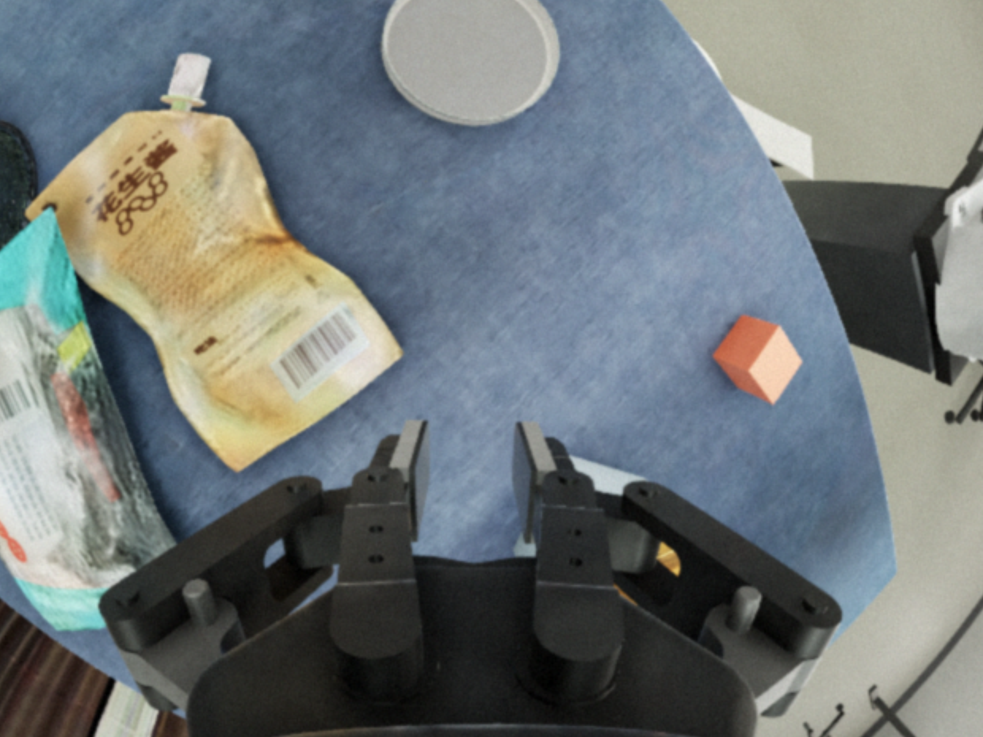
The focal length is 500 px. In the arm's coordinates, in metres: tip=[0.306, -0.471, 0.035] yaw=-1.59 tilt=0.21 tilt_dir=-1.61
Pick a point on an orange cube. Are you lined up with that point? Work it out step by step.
Orange cube: at (749, 349)
Where the gripper would land: (425, 367)
Offset right in the image ≈ 0.187 m
Offset up in the image ≈ 0.015 m
Image right, in the arm's axes = (cos(yaw), sin(yaw)) = (cos(-1.59), sin(-1.59)) = (-0.019, -1.000)
Image up, in the arm's axes = (-sin(yaw), cos(yaw)) = (1.000, -0.019)
Move = offset right * image right + offset up * image up = 0.187 * (-0.019, -1.000) + 0.015 * (1.000, -0.019) = (0.011, -0.187) m
New position = tip + move = (0.306, -0.471) + (0.011, -0.187) = (0.317, -0.658) m
Length of the move = sqrt(0.011^2 + (-0.187)^2) = 0.187 m
Lined up (within 0.02 m)? 0.187 >= 0.02, so no
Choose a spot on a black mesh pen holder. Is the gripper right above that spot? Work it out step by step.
Black mesh pen holder: at (0, 141)
Where the gripper would land: (425, 367)
Offset right in the image ≈ -0.219 m
Offset up in the image ≈ 0.142 m
Image right, in the arm's axes = (cos(yaw), sin(yaw)) = (cos(-1.59), sin(-1.59)) = (-0.019, -1.000)
Image up, in the arm's axes = (-sin(yaw), cos(yaw)) = (1.000, -0.019)
Move = offset right * image right + offset up * image up = -0.219 * (-0.019, -1.000) + 0.142 * (1.000, -0.019) = (0.146, 0.216) m
New position = tip + move = (0.306, -0.471) + (0.146, 0.216) = (0.452, -0.255) m
Length of the move = sqrt(0.146^2 + 0.216^2) = 0.261 m
Lined up (within 0.02 m)? 0.261 >= 0.02, so no
